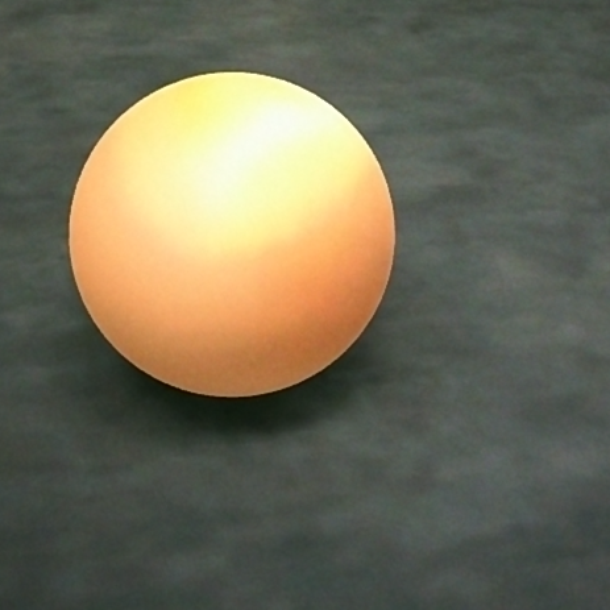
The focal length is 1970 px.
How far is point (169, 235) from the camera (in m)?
0.348
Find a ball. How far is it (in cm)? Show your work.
Position in the image: (224, 200)
Edges: (70, 234), (394, 234)
Span in the image = 394 - 70 = 324 px
Real span: about 6.0 cm
Distance = focal length * real span / span in the image = 1970 * 6.0 / 324 = 36.5 cm
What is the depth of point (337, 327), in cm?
36.2
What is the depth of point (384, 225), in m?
0.368
